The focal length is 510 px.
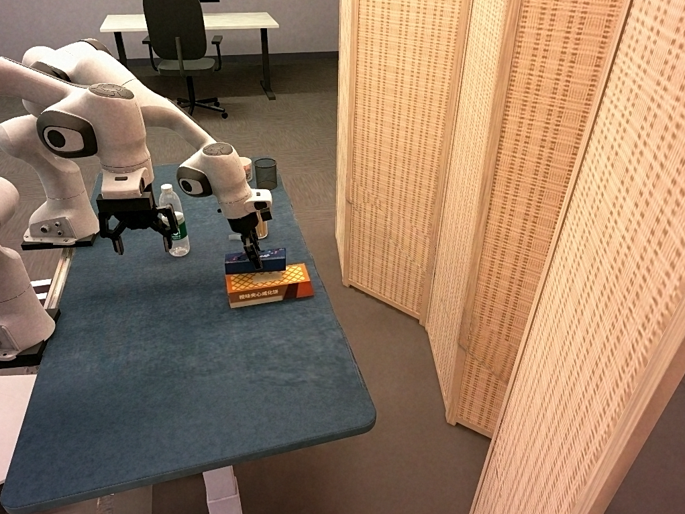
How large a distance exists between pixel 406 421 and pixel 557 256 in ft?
4.131

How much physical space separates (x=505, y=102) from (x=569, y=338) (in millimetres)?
781

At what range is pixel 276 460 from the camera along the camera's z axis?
6.093 ft

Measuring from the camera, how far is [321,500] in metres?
1.732

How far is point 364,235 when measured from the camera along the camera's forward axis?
8.090 feet

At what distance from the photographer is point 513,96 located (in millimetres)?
1339

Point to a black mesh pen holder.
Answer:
(264,170)

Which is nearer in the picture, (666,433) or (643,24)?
(643,24)

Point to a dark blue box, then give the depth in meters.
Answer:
(237, 263), 1.385 meters

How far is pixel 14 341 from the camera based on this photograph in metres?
1.219

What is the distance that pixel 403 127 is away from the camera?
2049mm

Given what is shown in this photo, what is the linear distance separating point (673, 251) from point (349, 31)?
6.086ft

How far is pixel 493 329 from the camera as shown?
1.695 metres

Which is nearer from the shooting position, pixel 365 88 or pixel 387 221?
pixel 365 88

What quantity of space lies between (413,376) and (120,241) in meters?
1.472

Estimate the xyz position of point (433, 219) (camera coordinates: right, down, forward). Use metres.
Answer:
(0.384, -0.157, 2.152)

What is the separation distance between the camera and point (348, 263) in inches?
103.45

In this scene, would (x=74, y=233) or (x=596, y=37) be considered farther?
(x=74, y=233)

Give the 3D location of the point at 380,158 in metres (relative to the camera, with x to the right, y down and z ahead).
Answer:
(0.166, -0.422, 2.192)
